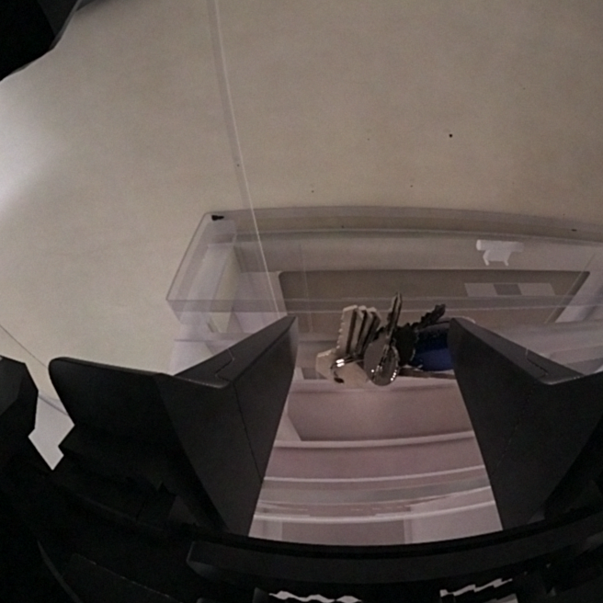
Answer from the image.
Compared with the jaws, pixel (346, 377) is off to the left.
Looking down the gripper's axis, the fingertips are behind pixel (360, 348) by 0.3 inches.
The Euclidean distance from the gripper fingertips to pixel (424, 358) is 1.3 inches.
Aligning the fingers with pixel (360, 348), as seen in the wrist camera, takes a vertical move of 0.5 inches down.
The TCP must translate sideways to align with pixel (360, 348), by 0.2 inches left.
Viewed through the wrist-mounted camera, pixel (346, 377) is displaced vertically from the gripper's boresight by 1.2 inches down.
